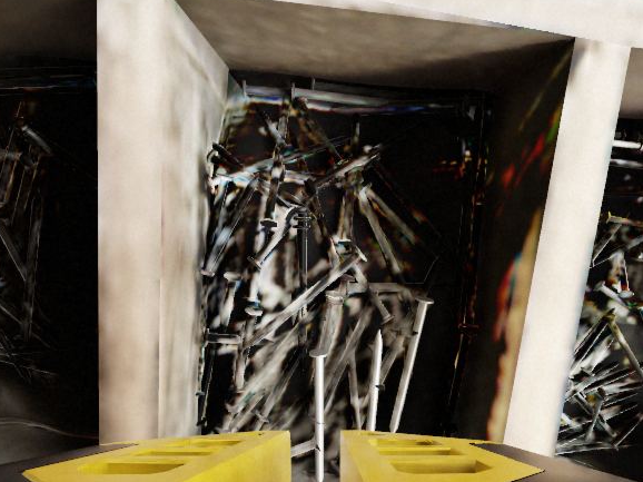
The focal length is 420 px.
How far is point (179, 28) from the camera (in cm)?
8.9
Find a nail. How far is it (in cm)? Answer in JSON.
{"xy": [259, 336], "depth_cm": 11.3}
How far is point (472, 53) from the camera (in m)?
0.10
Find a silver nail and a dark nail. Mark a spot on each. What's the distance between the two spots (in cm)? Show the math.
Silver nail: pixel (398, 404), depth ~ 11.8 cm
Dark nail: pixel (26, 316), depth ~ 13.2 cm
Gap in the image plane ~ 11.8 cm
Depth gap = 13.2 - 11.8 = 1.4 cm
Total distance = sqrt(gap in the image plane**2 + depth gap**2) = sqrt(11.8**2 + 1.4**2) = 11.9 cm
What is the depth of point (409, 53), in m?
0.10
